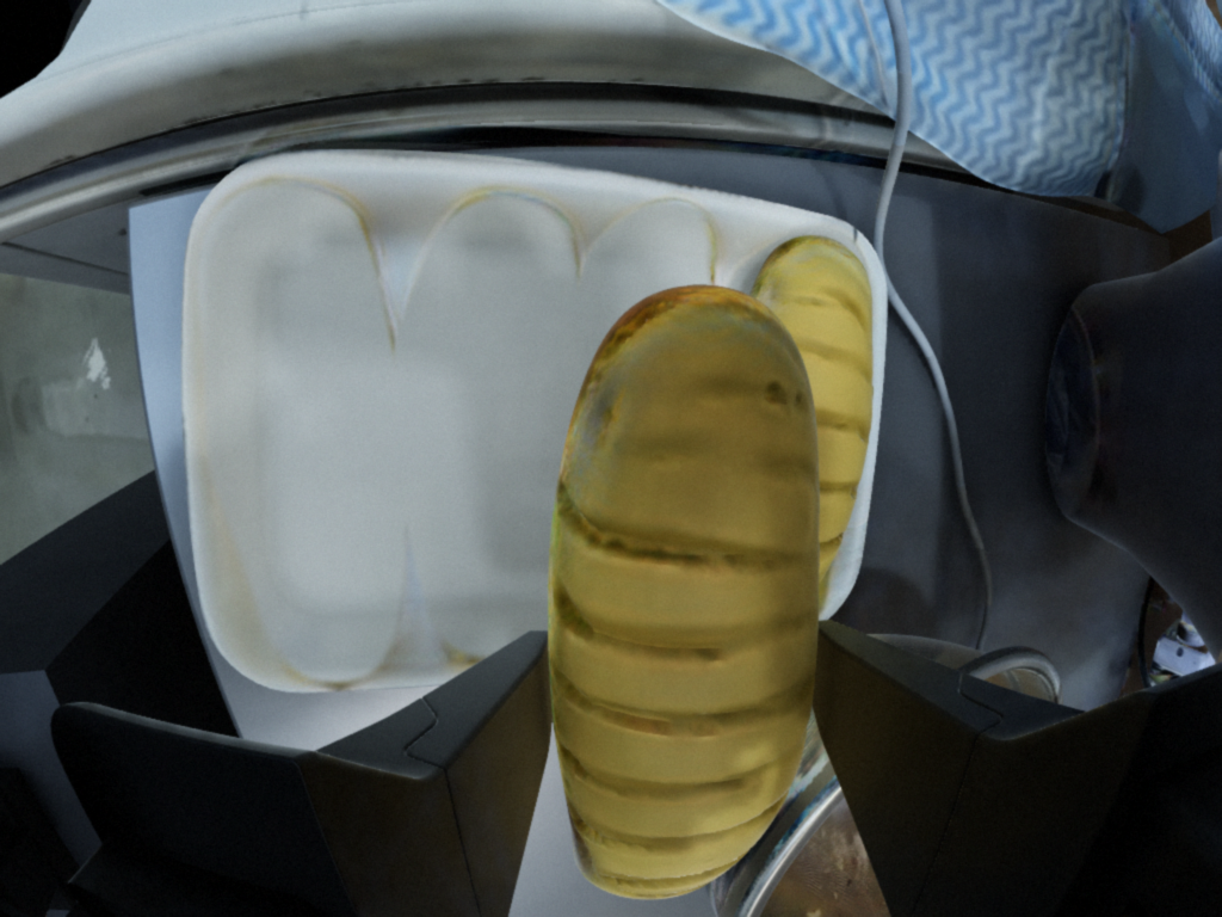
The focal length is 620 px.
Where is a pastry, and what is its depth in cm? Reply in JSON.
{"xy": [631, 557], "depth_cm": 8.1}
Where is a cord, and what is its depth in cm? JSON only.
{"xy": [901, 49], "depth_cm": 11.9}
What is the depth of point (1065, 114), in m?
0.152
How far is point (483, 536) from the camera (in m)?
0.183
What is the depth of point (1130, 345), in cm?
22.3
